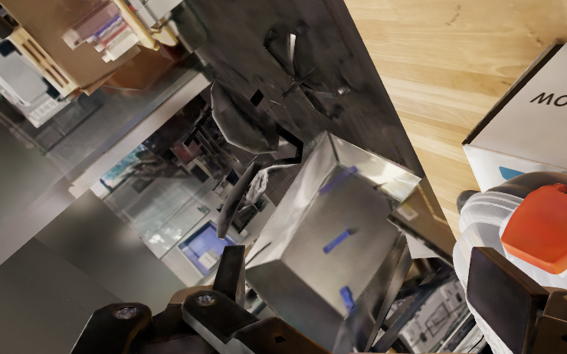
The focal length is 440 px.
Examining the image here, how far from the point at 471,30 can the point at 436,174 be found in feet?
0.903

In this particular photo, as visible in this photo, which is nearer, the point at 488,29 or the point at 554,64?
the point at 554,64

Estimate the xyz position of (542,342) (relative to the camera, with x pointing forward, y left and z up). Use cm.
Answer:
(9.0, -5.3, -3.4)

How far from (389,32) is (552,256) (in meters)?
0.337

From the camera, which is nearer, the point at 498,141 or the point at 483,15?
the point at 498,141

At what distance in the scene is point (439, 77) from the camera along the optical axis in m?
0.452

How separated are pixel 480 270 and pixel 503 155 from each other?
0.141 metres

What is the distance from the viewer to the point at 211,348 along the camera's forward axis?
0.110 meters

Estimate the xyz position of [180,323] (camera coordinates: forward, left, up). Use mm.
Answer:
(112, 26, -37)

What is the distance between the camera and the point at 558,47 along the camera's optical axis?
1.030 ft

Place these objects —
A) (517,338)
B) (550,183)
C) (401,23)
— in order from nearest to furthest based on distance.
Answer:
(517,338), (550,183), (401,23)

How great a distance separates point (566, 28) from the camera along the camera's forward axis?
0.307 meters

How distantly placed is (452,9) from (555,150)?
0.578 ft

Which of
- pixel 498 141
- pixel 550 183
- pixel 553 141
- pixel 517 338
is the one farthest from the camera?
pixel 498 141

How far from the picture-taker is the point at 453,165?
561 mm

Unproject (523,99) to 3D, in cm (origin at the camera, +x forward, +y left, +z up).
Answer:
(29.4, -16.1, 5.2)

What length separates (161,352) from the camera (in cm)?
10.5

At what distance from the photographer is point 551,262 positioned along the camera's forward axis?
6.90 inches

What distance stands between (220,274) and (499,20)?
1.056 ft

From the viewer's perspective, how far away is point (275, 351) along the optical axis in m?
0.086

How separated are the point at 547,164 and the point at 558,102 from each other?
0.055 m

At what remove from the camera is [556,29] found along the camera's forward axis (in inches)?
12.33

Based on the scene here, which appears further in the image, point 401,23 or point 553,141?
point 401,23
